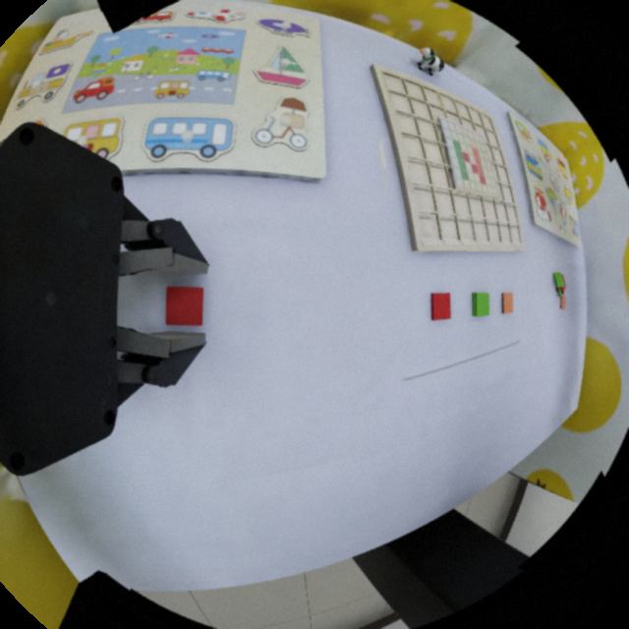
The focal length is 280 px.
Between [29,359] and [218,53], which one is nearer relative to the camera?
[29,359]

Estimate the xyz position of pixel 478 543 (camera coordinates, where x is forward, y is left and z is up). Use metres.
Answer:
(0.279, -0.247, -0.345)

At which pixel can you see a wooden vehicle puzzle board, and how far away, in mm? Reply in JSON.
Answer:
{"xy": [126, 68], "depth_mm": 136}

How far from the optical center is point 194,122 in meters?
0.164

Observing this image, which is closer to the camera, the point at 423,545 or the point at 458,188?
the point at 458,188

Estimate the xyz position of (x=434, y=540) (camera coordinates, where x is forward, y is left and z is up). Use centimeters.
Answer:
(31.2, -18.5, -34.6)

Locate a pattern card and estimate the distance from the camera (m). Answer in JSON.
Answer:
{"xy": [467, 171], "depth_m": 0.262}

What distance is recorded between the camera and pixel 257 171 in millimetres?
185

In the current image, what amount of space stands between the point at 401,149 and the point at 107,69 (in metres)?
0.282

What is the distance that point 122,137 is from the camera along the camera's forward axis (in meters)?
0.146

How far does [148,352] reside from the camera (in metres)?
0.103

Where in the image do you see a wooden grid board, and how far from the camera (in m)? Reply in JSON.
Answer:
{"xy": [455, 219], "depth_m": 0.258}

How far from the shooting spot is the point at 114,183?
0.064m

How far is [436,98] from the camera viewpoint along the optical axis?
255 mm

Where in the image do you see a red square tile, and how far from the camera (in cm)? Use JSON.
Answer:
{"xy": [192, 304], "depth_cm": 17.8}

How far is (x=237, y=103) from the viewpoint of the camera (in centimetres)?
17.5

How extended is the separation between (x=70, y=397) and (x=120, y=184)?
0.061 metres

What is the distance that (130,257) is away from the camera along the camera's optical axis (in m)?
0.089

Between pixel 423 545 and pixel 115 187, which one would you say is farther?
pixel 423 545

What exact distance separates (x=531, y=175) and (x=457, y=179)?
23.2cm
